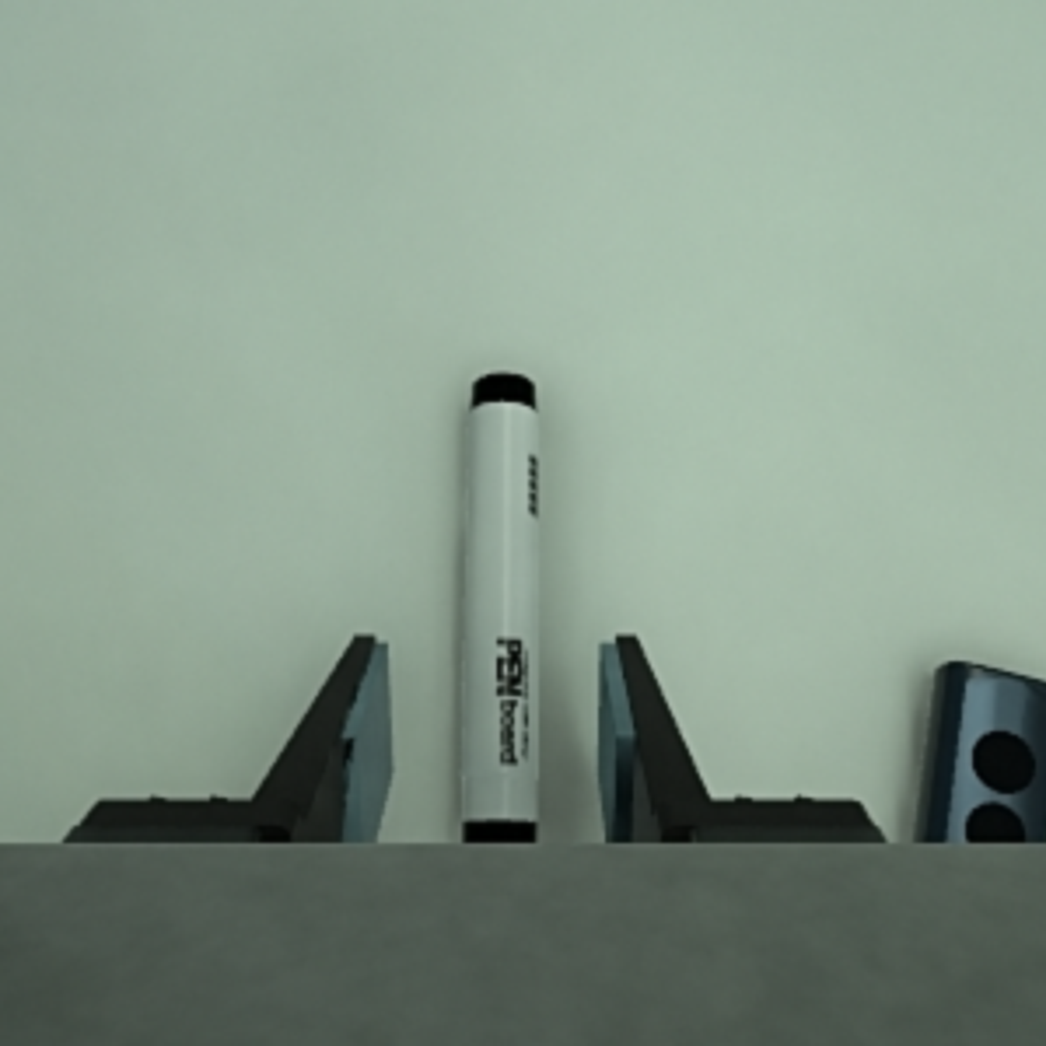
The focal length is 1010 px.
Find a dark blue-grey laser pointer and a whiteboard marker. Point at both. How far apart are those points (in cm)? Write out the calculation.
Dark blue-grey laser pointer: at (991, 743), depth ~ 21.2 cm
Whiteboard marker: at (512, 638), depth ~ 21.7 cm
Difference across the image ~ 10.3 cm
Depth difference = 21.7 - 21.2 = 0.5 cm
Straight-line distance = sqrt(difference across the image**2 + depth difference**2) = sqrt(10.3**2 + 0.5**2) = 10.3 cm
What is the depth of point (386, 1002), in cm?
9.2
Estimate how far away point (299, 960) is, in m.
0.098
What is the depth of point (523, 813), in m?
0.208
